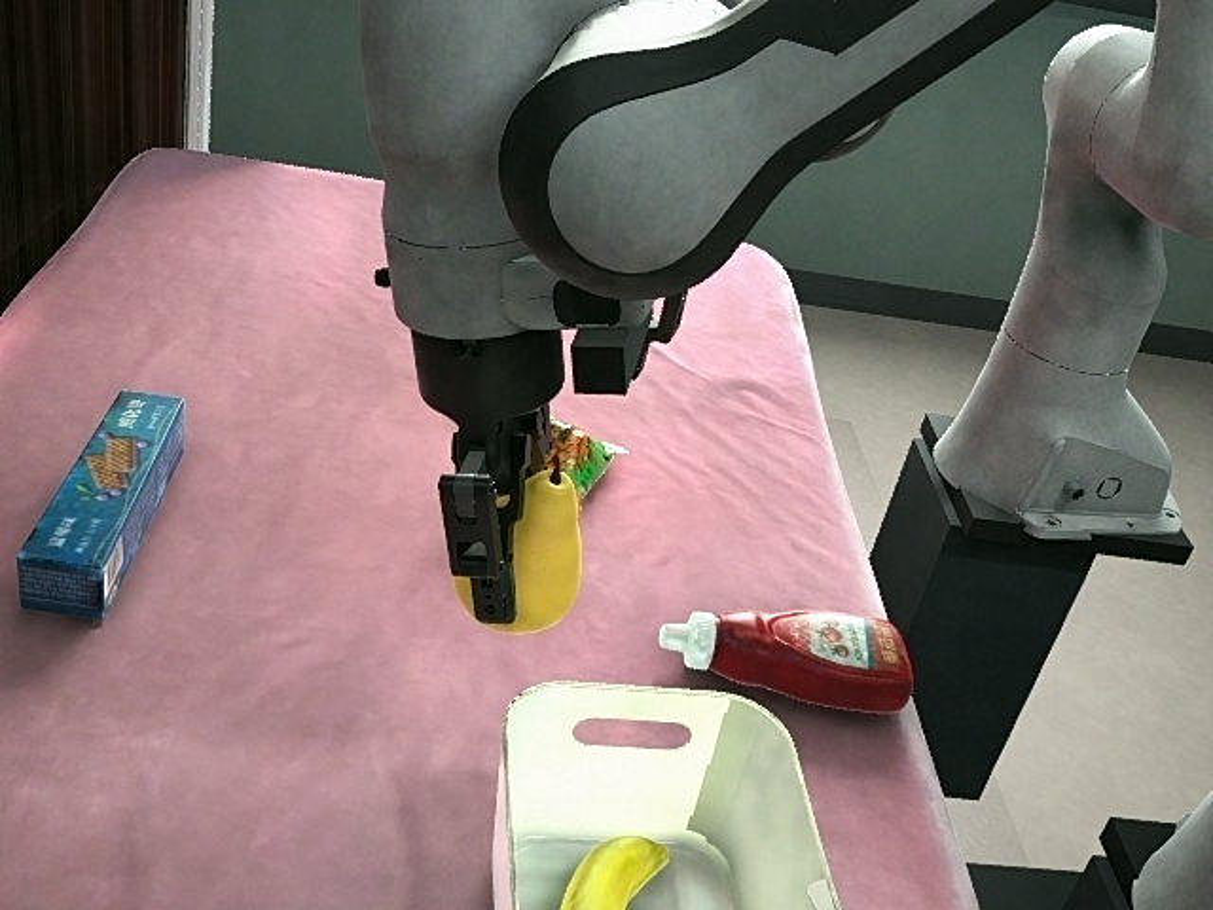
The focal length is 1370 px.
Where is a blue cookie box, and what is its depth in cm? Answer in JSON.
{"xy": [122, 455], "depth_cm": 96.5}
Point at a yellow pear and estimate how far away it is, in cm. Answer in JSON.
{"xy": [554, 520], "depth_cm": 71.5}
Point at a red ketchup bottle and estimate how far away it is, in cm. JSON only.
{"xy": [863, 660], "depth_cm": 94.2}
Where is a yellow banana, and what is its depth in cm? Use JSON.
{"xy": [632, 857], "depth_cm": 76.3}
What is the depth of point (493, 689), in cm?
90.6
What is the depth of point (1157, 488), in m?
1.199
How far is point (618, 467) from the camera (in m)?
1.159
